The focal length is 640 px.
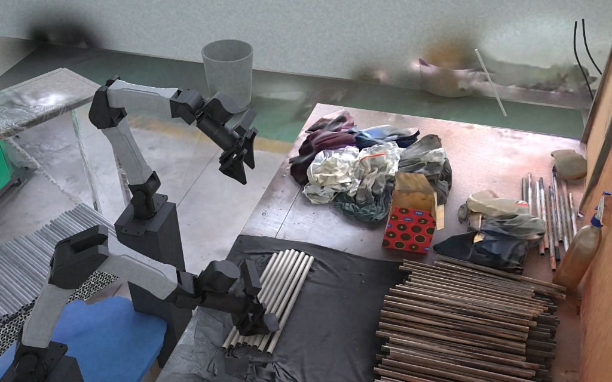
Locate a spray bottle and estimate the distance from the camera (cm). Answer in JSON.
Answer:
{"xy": [577, 257], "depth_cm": 163.1}

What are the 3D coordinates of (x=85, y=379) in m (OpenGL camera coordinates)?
(-0.677, -0.580, -1.953)

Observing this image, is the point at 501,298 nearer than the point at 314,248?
Yes

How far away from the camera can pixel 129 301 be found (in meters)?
2.208

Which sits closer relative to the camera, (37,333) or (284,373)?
(37,333)

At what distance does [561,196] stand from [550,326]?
1.996 feet

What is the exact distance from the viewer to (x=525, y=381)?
145.1cm

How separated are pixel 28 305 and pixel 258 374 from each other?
1.113 meters

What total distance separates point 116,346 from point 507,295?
1.221 metres

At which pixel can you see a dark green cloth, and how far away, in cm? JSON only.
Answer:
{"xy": [368, 209], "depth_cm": 193.5}

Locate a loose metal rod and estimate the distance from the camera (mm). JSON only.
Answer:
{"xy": [557, 259], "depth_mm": 1815}

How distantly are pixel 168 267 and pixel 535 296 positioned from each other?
95.8 cm

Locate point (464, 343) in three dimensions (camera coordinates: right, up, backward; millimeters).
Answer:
(386, -371, -1550)

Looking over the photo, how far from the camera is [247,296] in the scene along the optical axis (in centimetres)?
150.3

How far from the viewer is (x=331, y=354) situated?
155.2 centimetres

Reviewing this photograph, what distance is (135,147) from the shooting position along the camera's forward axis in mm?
1819

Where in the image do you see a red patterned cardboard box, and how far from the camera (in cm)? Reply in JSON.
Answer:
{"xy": [415, 228], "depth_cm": 179.0}

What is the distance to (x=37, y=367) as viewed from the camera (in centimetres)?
145.7

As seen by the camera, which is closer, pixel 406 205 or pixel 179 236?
pixel 406 205

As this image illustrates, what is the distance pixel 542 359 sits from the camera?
4.980ft

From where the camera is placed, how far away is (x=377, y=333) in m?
1.556
